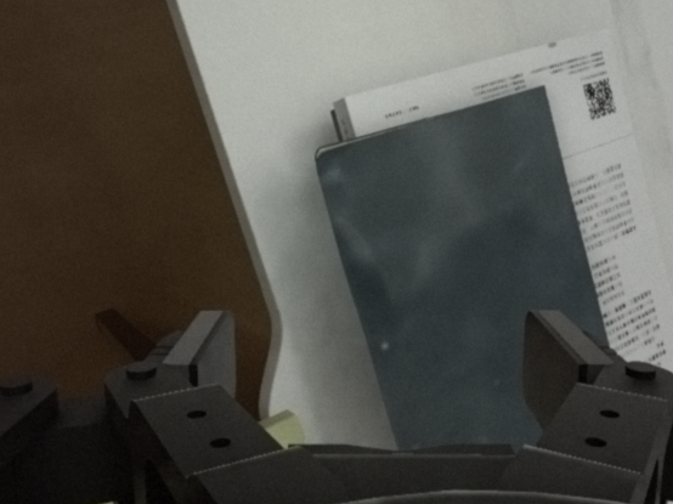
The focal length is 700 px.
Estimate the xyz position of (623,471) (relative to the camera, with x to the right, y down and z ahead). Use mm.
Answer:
(30, 23, 71)

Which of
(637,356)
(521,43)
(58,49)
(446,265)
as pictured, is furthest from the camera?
(58,49)

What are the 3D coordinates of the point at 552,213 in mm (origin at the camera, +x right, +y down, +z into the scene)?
(117, -21, 376)

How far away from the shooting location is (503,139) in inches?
14.22

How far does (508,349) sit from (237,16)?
0.734 ft

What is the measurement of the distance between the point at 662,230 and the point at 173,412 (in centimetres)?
48.6

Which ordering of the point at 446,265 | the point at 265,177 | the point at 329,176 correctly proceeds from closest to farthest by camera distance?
the point at 329,176 → the point at 446,265 → the point at 265,177

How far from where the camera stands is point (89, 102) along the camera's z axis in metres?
1.002

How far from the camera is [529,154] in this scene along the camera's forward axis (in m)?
0.369

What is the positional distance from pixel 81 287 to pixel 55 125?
0.230 meters

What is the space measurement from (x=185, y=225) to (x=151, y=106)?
0.602ft

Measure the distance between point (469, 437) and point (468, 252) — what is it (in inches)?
3.69

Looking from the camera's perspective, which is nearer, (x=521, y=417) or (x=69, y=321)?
(x=521, y=417)

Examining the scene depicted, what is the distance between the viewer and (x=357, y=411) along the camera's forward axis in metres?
0.394

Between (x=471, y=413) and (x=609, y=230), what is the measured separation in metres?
0.142

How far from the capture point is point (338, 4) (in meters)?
0.388

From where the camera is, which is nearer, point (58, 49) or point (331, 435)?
point (331, 435)

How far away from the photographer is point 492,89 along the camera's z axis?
1.212 ft

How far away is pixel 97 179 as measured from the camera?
1.007m

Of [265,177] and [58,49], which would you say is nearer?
[265,177]

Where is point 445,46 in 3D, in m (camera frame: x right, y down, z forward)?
(0.066, -0.124, 0.419)

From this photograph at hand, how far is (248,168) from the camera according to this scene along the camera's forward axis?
366 mm

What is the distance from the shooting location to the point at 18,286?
963mm
